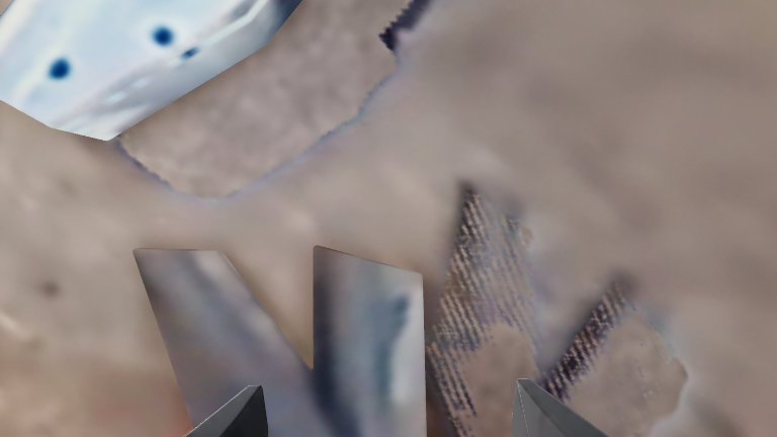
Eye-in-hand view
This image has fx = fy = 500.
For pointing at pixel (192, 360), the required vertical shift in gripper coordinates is down.
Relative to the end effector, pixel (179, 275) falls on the left.
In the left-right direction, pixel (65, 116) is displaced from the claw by 9.1 centimetres left.
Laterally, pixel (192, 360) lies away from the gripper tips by 6.8 centimetres left.
